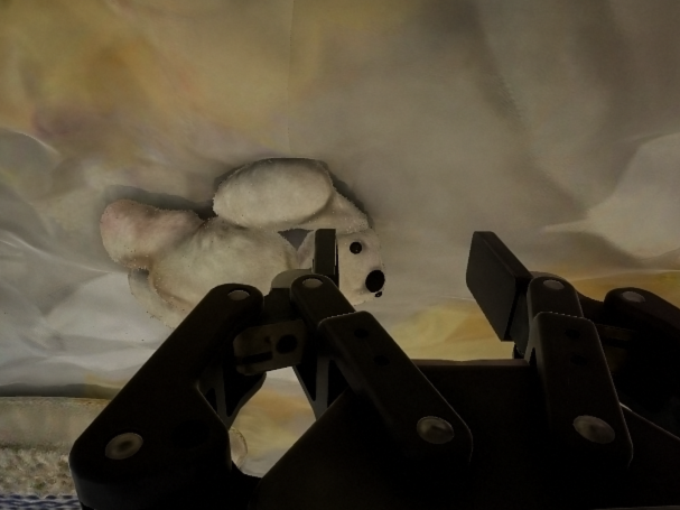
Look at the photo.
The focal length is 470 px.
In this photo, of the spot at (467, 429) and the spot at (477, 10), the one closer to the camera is the spot at (467, 429).
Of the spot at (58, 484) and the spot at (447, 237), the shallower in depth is the spot at (447, 237).
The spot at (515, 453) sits 7.9 cm from the camera.
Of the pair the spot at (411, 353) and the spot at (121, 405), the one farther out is the spot at (411, 353).
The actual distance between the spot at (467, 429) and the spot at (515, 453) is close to 1.2 cm.
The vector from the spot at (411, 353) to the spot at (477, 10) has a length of 37.6 cm.
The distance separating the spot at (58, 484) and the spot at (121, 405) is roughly 67.6 cm.
